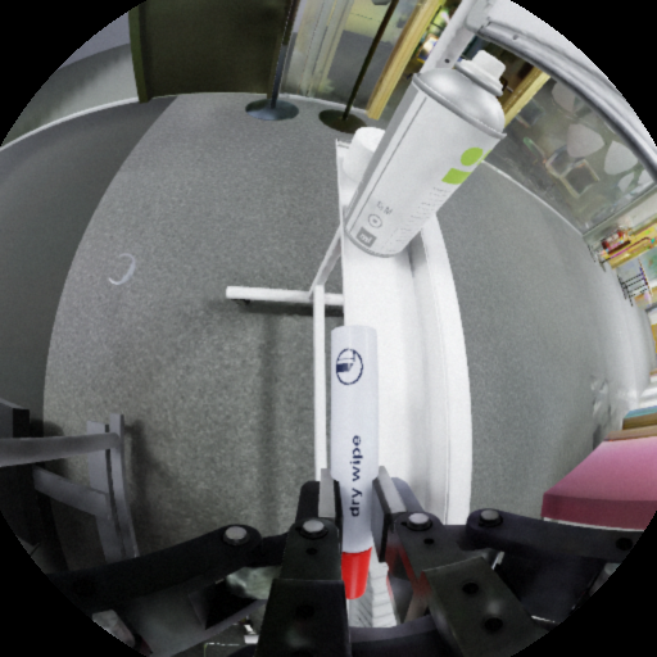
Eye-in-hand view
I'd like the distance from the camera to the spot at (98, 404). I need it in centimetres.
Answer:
61 centimeters
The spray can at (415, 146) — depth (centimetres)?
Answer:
12 centimeters
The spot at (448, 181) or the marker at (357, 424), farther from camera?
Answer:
the spot at (448, 181)
